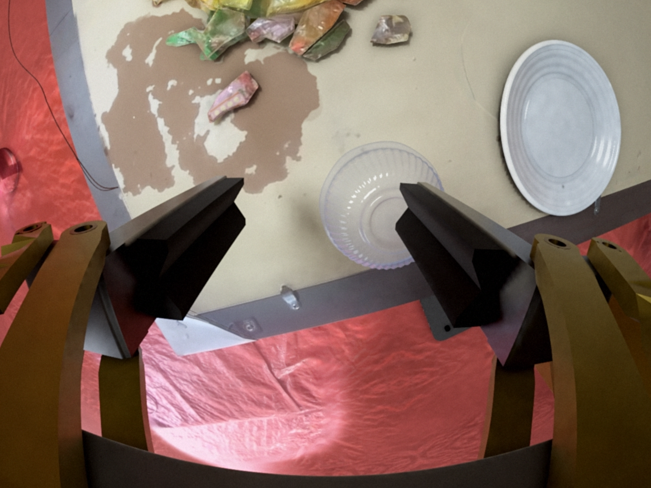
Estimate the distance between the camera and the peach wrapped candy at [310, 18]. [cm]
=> 13.8
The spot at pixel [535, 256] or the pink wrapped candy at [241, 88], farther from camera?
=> pink wrapped candy at [241, 88]
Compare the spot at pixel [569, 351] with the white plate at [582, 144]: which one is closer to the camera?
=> spot at pixel [569, 351]
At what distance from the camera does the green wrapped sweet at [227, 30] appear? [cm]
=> 13.9
